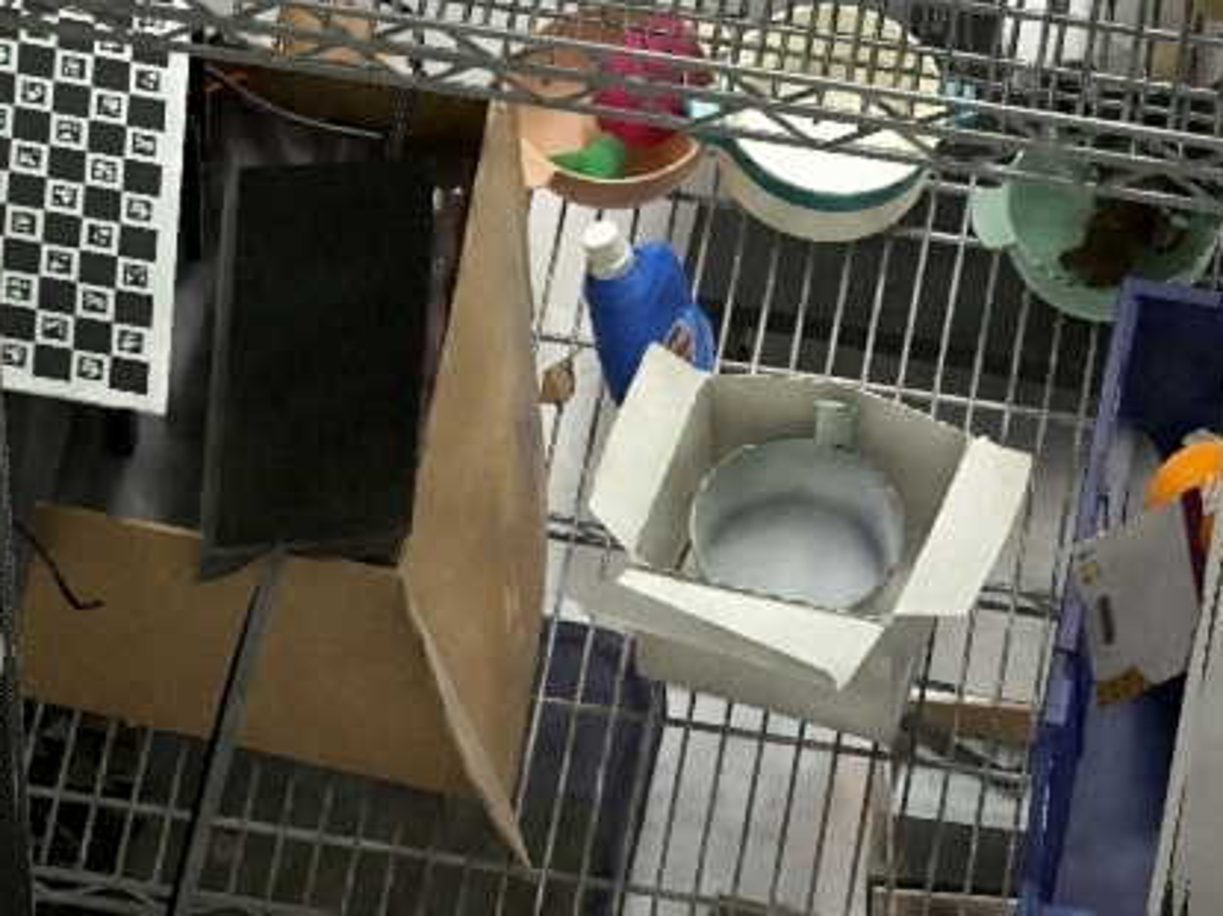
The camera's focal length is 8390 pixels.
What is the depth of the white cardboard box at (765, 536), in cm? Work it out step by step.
Actual span ≈ 20.5 cm
Endpoints: (592, 488), (975, 596)
Span in the image = √((975 - 592)² + (596 - 488)²) = 398 px
Depth = focal length · actual span / span in the image = 8390 · 20.5 / 398 = 432.1 cm
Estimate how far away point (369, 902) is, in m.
4.767
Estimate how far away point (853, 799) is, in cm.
488.3
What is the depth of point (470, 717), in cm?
434.0
